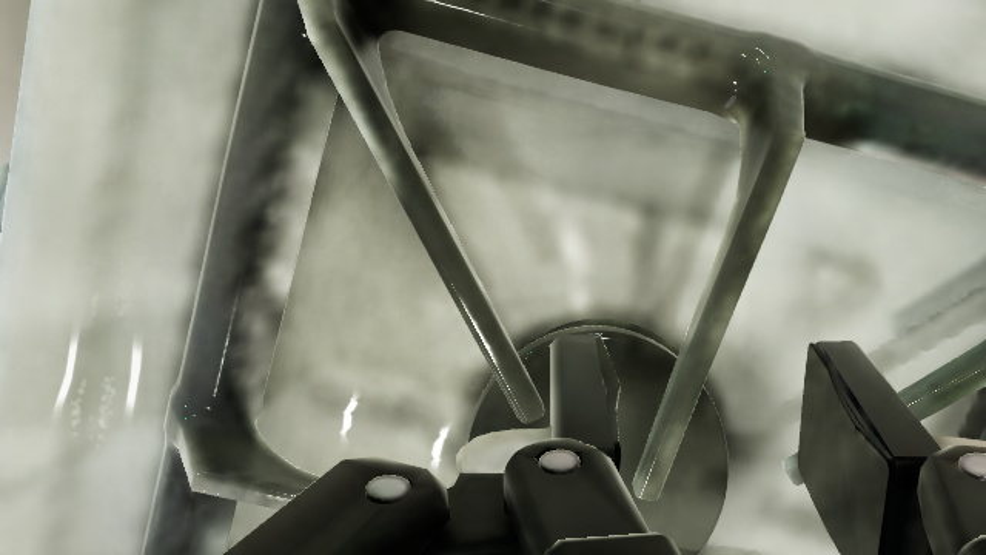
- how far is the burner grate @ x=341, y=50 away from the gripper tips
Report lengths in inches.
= 4.4
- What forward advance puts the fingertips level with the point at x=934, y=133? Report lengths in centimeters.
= 11.0
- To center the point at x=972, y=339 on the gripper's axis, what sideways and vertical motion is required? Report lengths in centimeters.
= 9.8 to the right / 4.6 down
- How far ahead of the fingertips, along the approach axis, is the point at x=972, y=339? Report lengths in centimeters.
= 13.9
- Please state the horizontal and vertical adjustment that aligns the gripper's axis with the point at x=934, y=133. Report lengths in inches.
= 2.7 to the right / 0.7 up
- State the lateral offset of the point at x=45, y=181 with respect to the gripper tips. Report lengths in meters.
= 0.139 to the left
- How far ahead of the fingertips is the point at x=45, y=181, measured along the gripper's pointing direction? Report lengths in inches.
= 4.1
